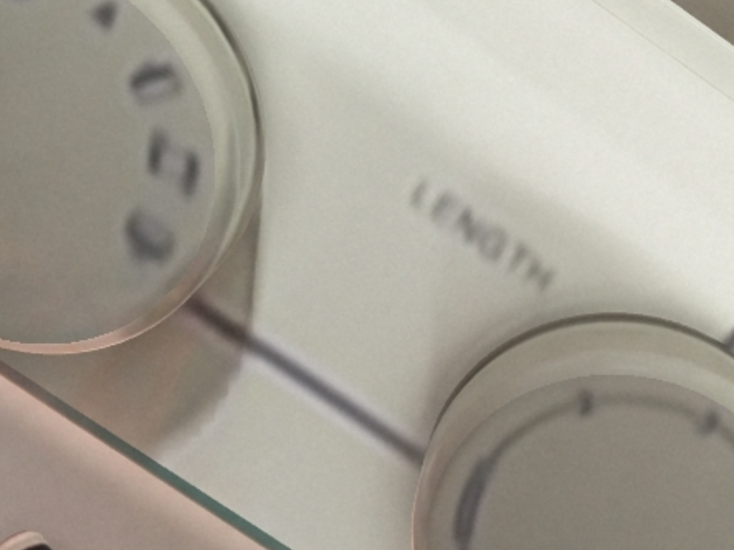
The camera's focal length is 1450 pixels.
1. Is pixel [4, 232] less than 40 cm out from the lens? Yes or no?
yes
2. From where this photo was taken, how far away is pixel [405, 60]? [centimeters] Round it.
16 cm
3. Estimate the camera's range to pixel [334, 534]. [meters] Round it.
0.17 m
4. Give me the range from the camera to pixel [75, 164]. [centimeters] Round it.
14 cm
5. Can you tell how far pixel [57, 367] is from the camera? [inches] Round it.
7 in
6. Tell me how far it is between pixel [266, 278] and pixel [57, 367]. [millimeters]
28 mm
